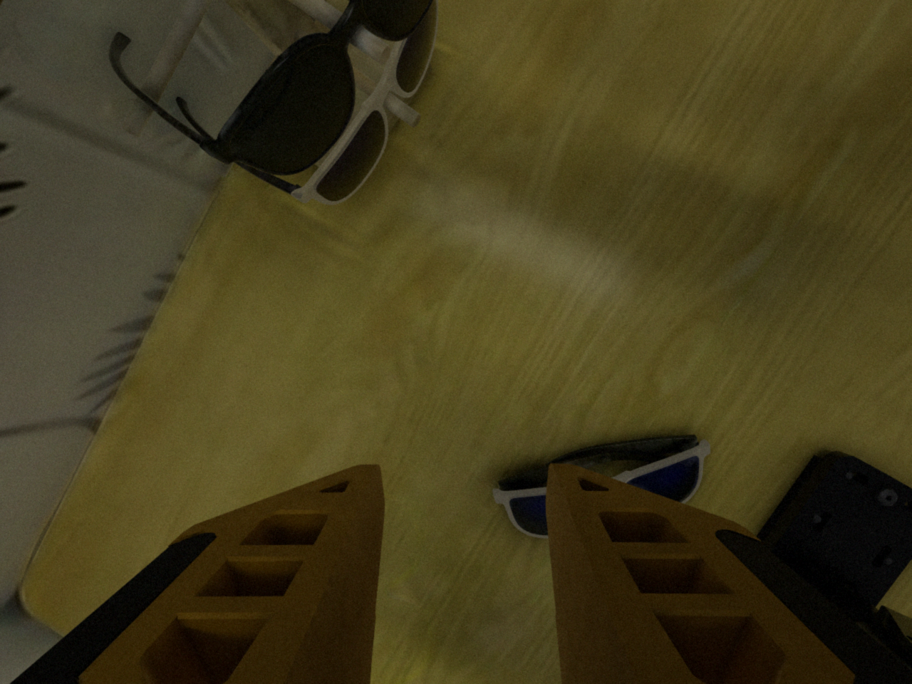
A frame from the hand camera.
**what correction lines the end effector up with the black sunglasses at x=270, y=115? horizontal and vertical**
left 7.7 cm, then up 6.1 cm

**Distance the end effector must still advance to draw even with the black sunglasses at x=270, y=115?**
about 12.9 cm

**Check the distance from my fingertips to the spot at x=466, y=248.**
about 24.2 cm

